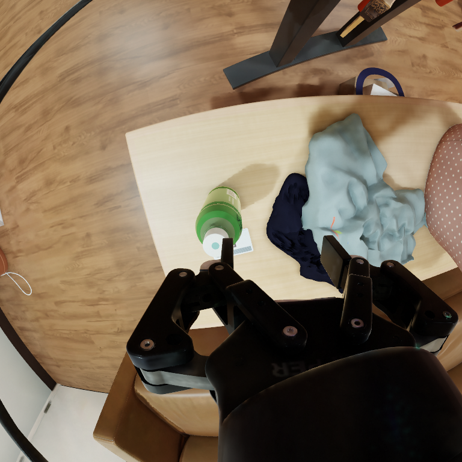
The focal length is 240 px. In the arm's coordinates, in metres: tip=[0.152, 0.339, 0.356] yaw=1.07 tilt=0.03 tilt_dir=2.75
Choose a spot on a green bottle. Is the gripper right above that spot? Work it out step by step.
Green bottle: pixel (227, 217)
Going straight down, the gripper lands at: (250, 180)
Offset right in the picture ≈ -0.040 m
Offset up in the picture ≈ -0.020 m
Picture right, in the arm's axes = (cos(yaw), sin(yaw)) = (cos(1.07), sin(1.07)) = (0.480, 0.877)
Picture up, in the arm's axes = (-sin(yaw), cos(yaw)) = (-0.877, 0.480)
Move = offset right * picture right + offset up * picture up = -0.040 * (0.480, 0.877) + (-0.020) * (-0.877, 0.480) = (-0.002, -0.045) m
New position = tip + move = (0.152, 0.339) + (-0.002, -0.045) = (0.150, 0.294) m
Length of the move = sqrt((-0.002)^2 + (-0.045)^2) = 0.045 m
Lined up (within 0.02 m)? 0.045 >= 0.02, so no
